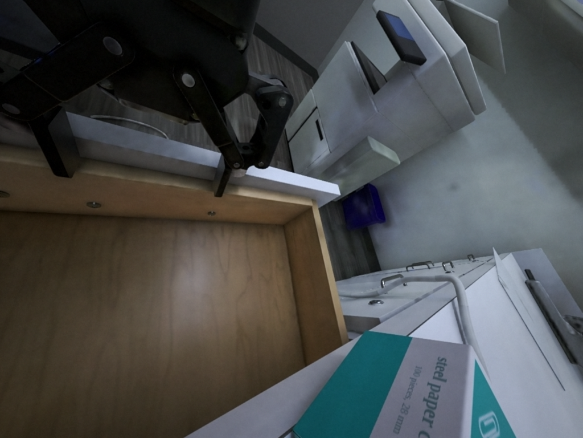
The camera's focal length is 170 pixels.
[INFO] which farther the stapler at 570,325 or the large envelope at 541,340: the stapler
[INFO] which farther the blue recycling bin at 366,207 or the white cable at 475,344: the blue recycling bin
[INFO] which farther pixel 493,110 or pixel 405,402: pixel 493,110
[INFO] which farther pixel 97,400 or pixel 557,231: pixel 557,231
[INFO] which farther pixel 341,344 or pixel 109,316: pixel 341,344
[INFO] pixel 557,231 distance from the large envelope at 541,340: 77.1 cm
